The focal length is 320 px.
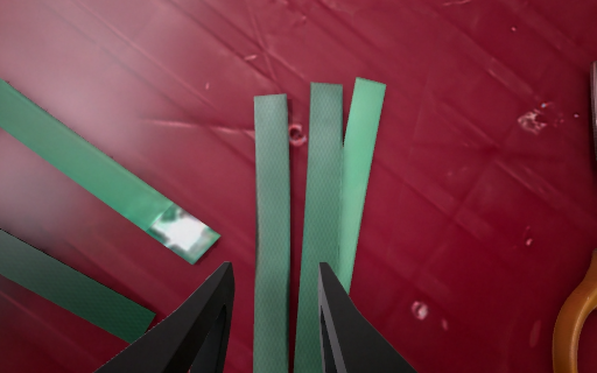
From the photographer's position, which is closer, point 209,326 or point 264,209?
point 209,326

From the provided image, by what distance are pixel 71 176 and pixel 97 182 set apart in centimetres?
1.1

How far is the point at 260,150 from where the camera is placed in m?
0.151

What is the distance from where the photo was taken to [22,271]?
5.24 inches

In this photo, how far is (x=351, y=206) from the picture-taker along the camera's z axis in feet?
0.505

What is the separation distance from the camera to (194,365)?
0.322 ft

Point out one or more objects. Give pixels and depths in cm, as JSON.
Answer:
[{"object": "green strip", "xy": [272, 127], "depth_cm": 15.1}]

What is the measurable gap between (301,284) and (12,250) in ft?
0.405

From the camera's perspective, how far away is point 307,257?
0.147 meters

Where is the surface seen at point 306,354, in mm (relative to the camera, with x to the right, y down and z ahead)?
(3, 76, 143)

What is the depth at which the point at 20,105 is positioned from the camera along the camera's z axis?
0.458 feet

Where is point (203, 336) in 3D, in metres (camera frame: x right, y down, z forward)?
(-0.025, 0.040, 0.085)

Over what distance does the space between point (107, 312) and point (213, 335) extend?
6.3cm

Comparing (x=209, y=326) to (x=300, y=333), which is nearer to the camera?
(x=209, y=326)

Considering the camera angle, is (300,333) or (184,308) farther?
(300,333)

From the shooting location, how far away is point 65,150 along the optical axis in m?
0.140

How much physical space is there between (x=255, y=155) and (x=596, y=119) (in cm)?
18.0

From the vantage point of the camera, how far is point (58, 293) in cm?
13.4
